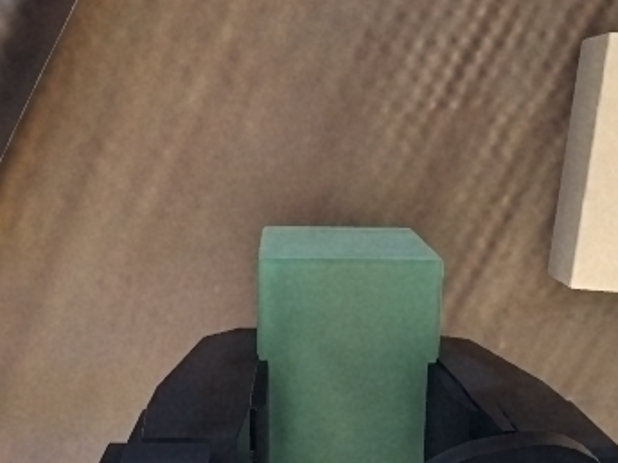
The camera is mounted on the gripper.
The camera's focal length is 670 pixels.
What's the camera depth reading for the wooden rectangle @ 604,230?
approx. 6.4in
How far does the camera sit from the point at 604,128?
approx. 6.3in
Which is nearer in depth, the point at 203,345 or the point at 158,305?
the point at 203,345
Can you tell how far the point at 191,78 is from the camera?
approx. 6.6in
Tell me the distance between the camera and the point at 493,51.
approx. 6.7in
